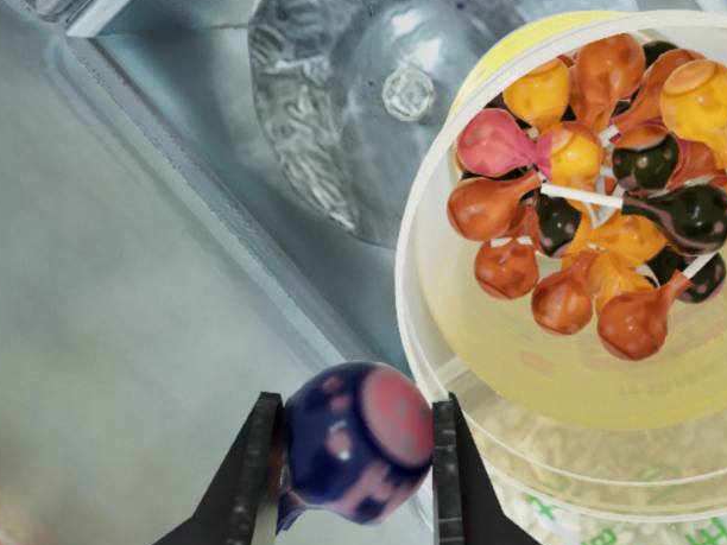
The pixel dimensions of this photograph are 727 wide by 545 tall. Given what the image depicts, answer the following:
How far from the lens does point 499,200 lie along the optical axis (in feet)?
0.989

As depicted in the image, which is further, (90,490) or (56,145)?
(56,145)

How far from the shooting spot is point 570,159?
28.5 centimetres

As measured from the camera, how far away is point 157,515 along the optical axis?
0.294 m

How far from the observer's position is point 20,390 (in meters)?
0.281

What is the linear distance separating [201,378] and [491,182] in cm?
16.3

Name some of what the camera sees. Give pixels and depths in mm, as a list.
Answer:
- yellow-orange lollipop (702, 111): 249 mm
- dark lollipop (680, 211): 266 mm
- orange-red lollipop (640, 325): 275 mm
- blue lollipop (353, 457): 117 mm

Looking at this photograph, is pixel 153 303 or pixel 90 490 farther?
pixel 153 303

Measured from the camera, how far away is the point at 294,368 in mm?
444

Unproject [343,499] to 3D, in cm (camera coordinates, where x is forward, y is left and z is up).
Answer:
(11.9, 0.3, -3.4)

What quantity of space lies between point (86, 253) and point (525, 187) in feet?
0.641

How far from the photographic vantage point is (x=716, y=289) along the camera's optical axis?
29.5cm

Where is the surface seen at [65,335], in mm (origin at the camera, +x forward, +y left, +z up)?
(316, 116, -25)

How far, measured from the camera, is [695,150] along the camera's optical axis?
0.286m

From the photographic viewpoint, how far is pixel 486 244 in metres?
0.315

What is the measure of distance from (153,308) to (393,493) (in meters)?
0.274

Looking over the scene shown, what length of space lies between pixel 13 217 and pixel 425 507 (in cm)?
26.9
